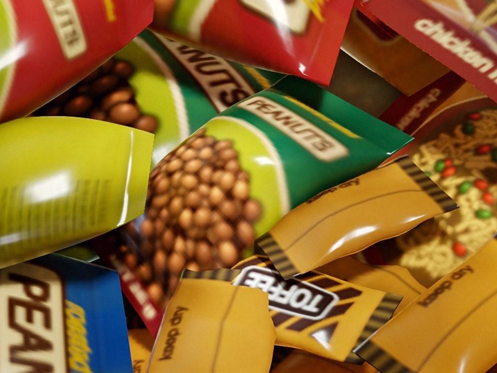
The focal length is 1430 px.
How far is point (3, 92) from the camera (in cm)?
34.2
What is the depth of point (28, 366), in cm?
33.1
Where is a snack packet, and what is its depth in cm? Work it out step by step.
Location: (73, 180)
Opposite edges: (62, 116), (62, 249)
Span in the image = 249 − 116 = 133 px
Physical span ≈ 3.4 cm
Distance = focal length × physical span ÷ span in the image = 1430 × 3.4 ÷ 133 = 36.6 cm
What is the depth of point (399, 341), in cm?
31.5
